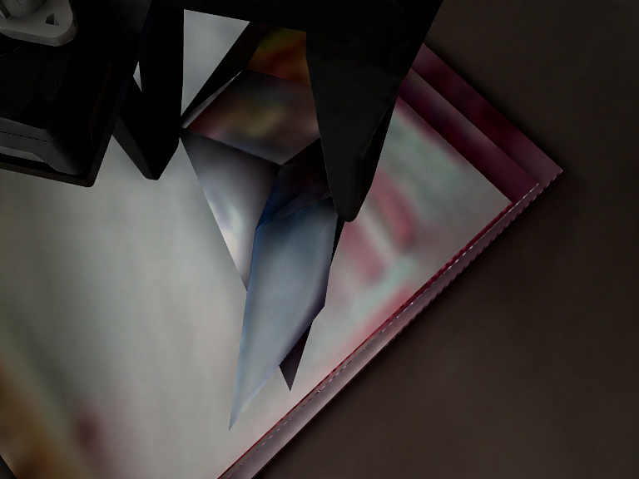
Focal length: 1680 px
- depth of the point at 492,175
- 0.421m
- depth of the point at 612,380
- 0.417m
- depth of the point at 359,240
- 0.425m
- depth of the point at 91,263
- 0.441m
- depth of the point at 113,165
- 0.442m
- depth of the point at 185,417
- 0.432m
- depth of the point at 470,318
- 0.426m
